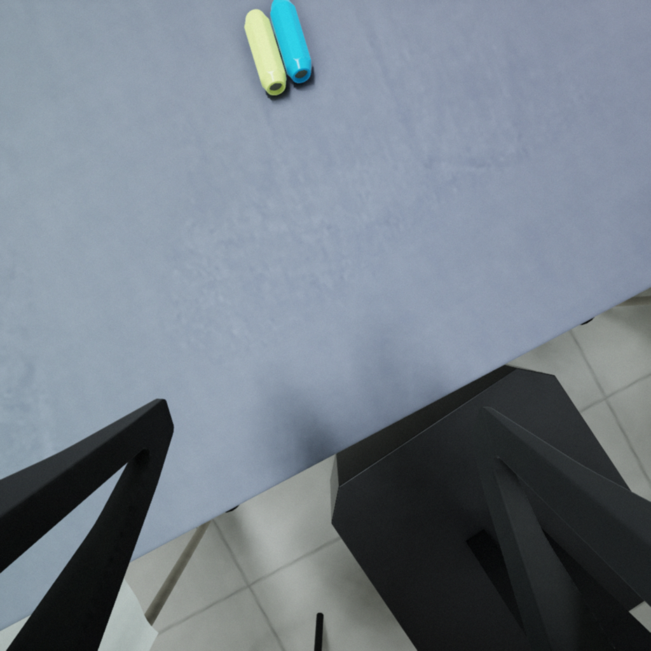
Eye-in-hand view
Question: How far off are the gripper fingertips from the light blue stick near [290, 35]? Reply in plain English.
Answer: The fingertips are 0.257 metres from the light blue stick near [290, 35].

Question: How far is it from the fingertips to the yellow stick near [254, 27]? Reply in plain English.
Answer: Distance is 0.265 metres.

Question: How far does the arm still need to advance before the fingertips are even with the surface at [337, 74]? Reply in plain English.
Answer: 0.229 metres in the pointing direction.

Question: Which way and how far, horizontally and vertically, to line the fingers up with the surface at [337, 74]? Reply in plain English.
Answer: Jog 0.006 metres to the right and 0.114 metres up.

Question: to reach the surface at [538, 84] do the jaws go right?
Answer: Yes

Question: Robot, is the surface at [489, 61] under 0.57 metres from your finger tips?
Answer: Yes

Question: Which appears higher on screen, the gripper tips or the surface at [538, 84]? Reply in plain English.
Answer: In the shot, the surface at [538, 84] appears higher than the gripper tips.

